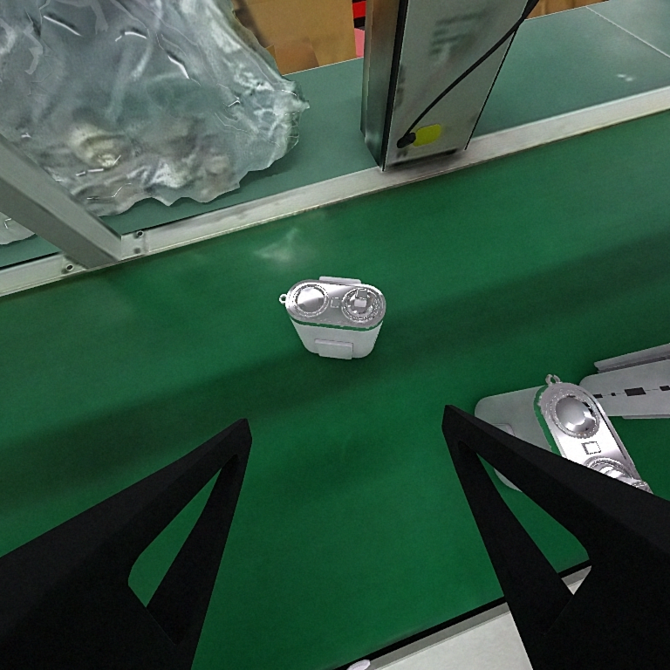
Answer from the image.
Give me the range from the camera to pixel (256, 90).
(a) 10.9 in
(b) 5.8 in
(a) 10.9 in
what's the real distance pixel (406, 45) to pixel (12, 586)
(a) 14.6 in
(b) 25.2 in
(a) 14.6 in
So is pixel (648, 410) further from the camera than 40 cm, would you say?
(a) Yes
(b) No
(b) No
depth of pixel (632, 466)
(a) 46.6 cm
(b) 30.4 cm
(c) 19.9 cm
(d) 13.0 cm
(d) 13.0 cm
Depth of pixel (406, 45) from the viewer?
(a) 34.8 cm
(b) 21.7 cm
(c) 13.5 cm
(b) 21.7 cm
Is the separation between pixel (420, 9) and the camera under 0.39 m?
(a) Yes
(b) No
(a) Yes
